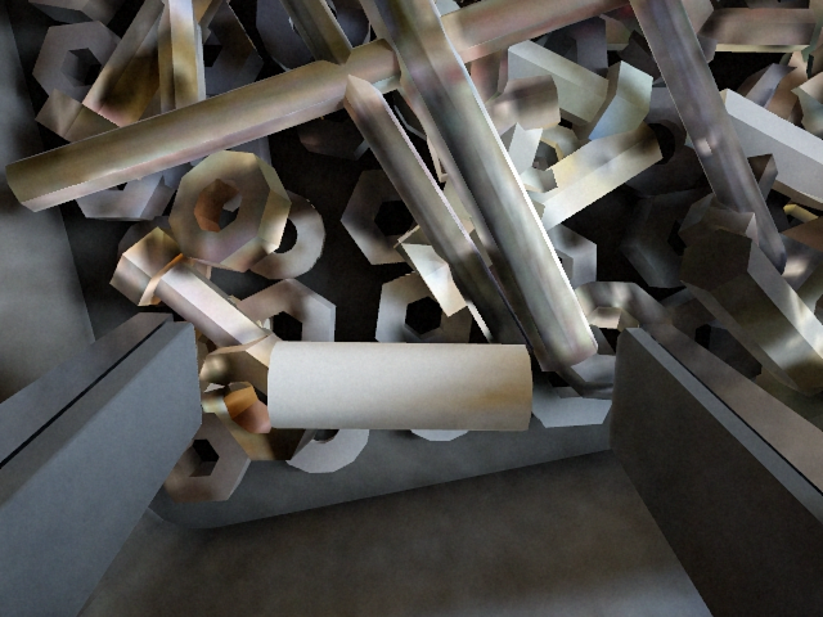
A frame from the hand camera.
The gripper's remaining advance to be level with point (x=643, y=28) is 3cm.
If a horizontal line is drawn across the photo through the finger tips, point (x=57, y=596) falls below it.
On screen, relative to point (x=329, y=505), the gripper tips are higher.
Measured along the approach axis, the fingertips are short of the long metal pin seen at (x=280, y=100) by 2cm.
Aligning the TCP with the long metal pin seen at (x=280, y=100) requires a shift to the left.
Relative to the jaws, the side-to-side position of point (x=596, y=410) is 3cm to the right.
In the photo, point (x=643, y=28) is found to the right of the gripper.
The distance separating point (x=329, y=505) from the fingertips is 5cm.
